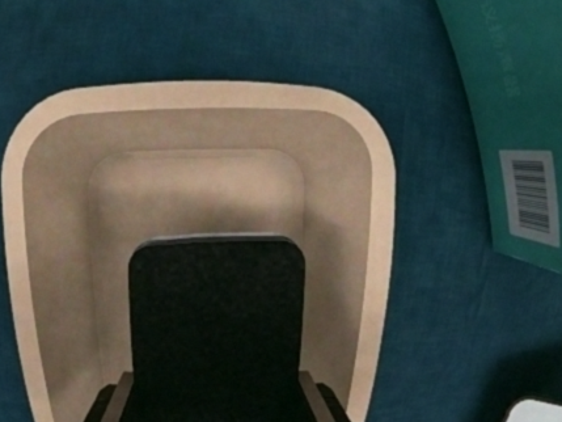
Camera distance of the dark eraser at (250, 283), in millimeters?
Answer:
Estimated at 113 mm.
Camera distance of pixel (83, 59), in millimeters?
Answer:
Estimated at 138 mm.
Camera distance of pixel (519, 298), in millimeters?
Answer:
Estimated at 206 mm.
